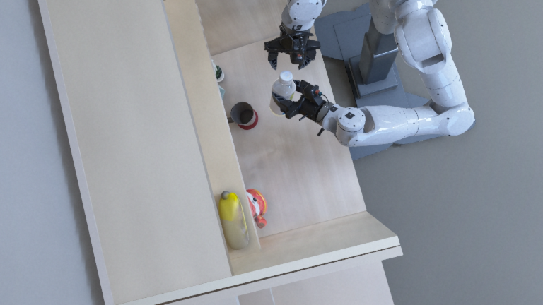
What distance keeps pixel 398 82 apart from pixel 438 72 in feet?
3.953

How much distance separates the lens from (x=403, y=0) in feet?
3.633

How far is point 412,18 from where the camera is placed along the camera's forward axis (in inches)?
43.27

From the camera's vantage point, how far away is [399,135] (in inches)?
48.93

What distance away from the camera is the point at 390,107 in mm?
1262

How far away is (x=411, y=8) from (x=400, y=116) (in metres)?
0.297

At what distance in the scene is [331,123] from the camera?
4.232ft

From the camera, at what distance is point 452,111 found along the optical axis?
123.7 centimetres

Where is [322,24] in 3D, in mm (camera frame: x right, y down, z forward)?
(280, -710, 2408)

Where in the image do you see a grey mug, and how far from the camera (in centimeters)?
[241, 115], 171.2 centimeters

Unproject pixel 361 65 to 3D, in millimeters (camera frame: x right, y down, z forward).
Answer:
(446, -432, 2155)

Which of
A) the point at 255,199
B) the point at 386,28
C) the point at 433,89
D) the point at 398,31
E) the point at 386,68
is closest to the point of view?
the point at 398,31

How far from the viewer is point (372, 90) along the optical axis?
2.261 metres

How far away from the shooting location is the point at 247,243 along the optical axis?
1.137 m

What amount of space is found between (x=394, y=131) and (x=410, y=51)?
23.1 centimetres

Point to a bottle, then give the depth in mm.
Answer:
[289,88], 1306 mm

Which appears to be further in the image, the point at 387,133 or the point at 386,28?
the point at 386,28

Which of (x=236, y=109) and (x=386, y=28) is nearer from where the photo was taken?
(x=386, y=28)

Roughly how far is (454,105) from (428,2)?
0.305m
